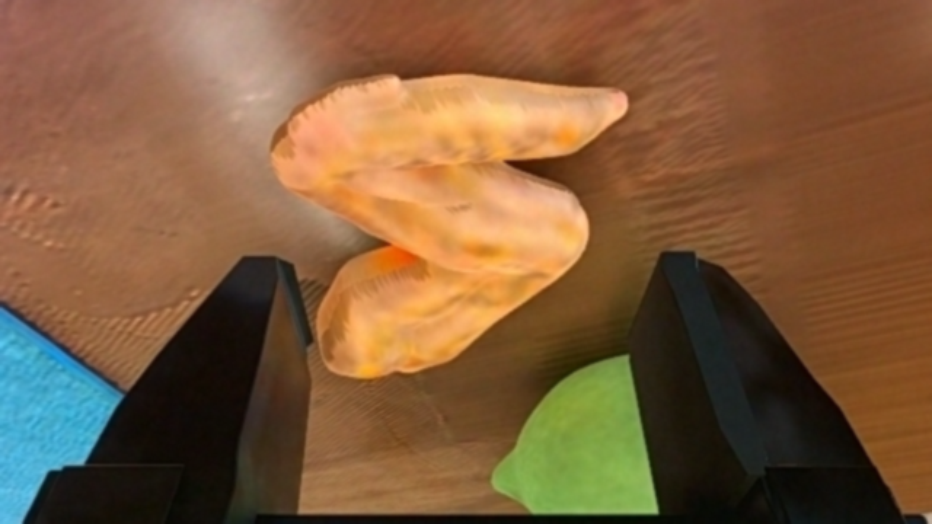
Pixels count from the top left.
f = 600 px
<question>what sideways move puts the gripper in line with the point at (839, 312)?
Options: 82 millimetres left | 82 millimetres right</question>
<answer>82 millimetres right</answer>
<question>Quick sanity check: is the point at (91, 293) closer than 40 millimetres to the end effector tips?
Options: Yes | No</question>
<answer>No</answer>
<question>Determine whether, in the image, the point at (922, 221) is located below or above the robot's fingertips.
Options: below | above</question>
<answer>above</answer>
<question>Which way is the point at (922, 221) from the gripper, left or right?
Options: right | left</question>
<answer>right</answer>
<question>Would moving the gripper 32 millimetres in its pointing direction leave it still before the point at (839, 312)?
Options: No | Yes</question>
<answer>No</answer>
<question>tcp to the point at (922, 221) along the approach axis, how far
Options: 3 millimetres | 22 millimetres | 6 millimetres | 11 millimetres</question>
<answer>22 millimetres</answer>
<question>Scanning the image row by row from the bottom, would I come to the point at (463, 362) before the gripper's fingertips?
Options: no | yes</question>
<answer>yes</answer>
